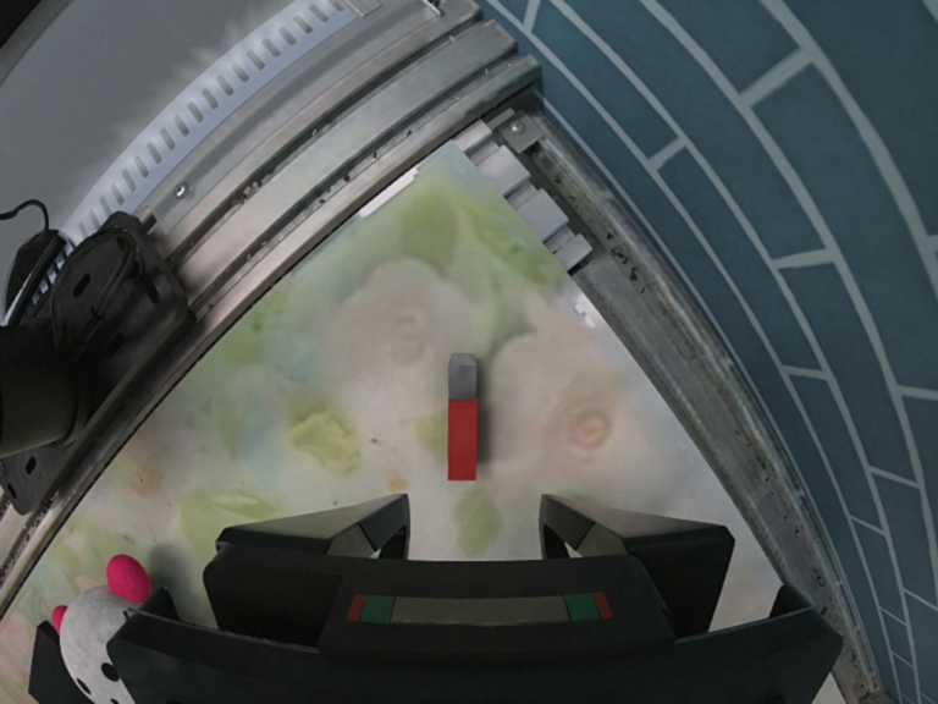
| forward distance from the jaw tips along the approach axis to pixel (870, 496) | 34 mm |
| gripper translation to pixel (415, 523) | 27 mm to the left, then 41 mm down, then 64 mm forward |
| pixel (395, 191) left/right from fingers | 36 mm to the left |
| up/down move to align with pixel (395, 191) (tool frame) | 116 mm up |
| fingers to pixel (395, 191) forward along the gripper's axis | 81 mm |
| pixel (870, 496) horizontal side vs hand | right |
